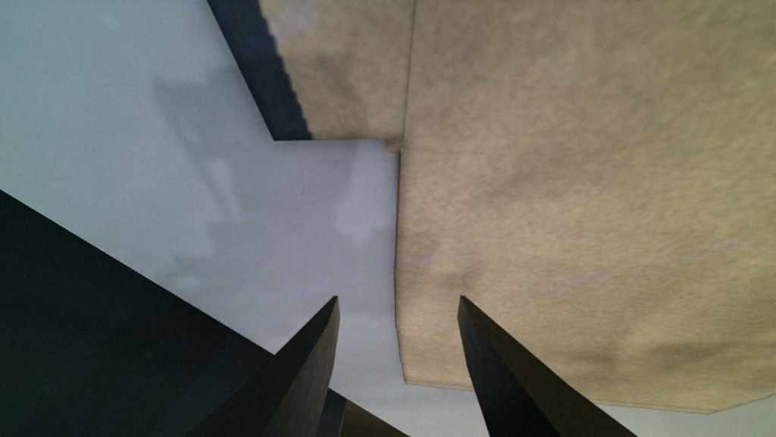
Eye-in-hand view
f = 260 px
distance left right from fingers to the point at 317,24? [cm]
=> left 2.3
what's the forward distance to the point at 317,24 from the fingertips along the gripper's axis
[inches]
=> 0.7
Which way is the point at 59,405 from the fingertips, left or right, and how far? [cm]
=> left 23.9
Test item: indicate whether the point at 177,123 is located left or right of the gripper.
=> left
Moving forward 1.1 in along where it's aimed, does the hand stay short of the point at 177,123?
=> yes
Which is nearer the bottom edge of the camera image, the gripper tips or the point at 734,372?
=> the point at 734,372
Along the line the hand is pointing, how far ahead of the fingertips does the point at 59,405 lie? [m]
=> 0.043
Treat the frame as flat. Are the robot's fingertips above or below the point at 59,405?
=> above
